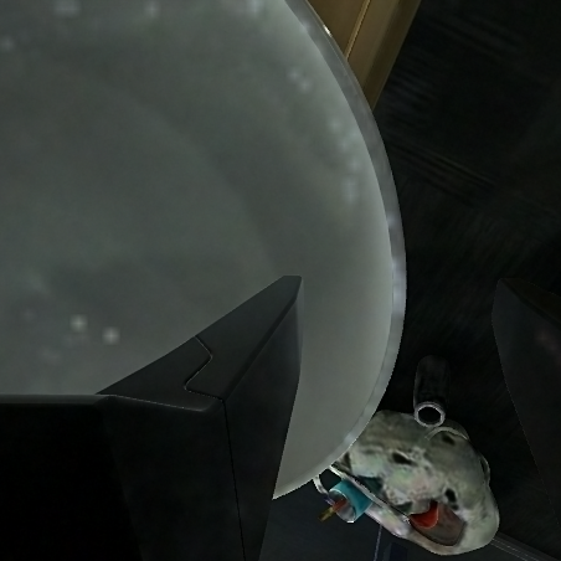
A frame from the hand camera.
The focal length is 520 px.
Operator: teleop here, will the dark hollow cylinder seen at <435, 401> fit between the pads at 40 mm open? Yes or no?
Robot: No.
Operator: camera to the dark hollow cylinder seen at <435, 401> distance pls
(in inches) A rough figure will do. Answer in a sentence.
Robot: Relative to the camera, the dark hollow cylinder seen at <435, 401> sits at a depth of 41 in.
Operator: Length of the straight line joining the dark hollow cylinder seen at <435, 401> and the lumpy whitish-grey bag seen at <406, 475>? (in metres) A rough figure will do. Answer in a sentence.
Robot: The Euclidean distance from the dark hollow cylinder seen at <435, 401> to the lumpy whitish-grey bag seen at <406, 475> measures 0.22 m.
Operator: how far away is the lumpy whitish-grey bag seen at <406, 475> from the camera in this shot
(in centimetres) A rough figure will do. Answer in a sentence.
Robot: The distance between the lens and the lumpy whitish-grey bag seen at <406, 475> is 116 cm.
